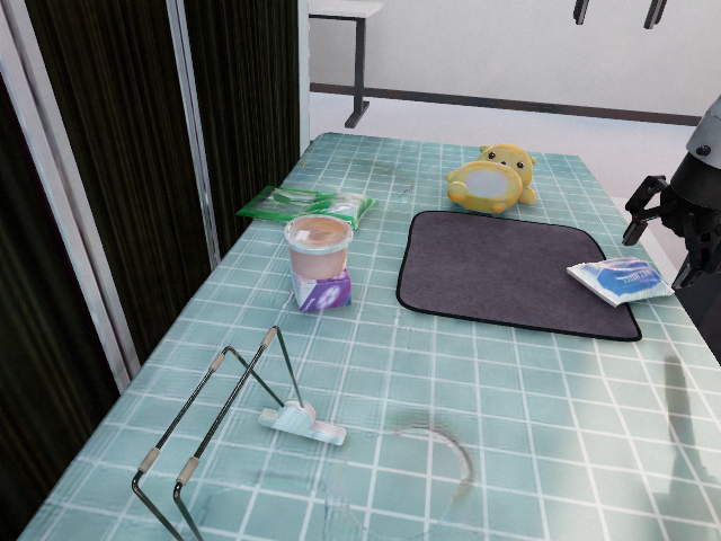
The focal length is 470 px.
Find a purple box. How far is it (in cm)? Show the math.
Position in the image: (314, 294)
Edge pixels: (292, 289), (351, 289)
Apparent size = 351 − 292 = 59 px
Physical size ≈ 7.7 cm
Depth = focal length × physical size ÷ apparent size = 470 × 7.7 ÷ 59 = 61.3 cm
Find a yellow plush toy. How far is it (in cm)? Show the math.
Position in the image: (492, 194)
Edge pixels: (445, 178), (531, 178)
Apparent size = 531 − 445 = 86 px
Physical size ≈ 15.3 cm
Depth = focal length × physical size ÷ apparent size = 470 × 15.3 ÷ 86 = 83.6 cm
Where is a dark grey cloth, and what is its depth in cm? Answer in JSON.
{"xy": [521, 276], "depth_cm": 68.0}
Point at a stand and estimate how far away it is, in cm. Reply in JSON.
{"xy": [297, 416], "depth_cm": 43.3}
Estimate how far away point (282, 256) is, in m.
0.707
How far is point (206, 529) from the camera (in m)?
0.373
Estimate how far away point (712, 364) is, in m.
0.552
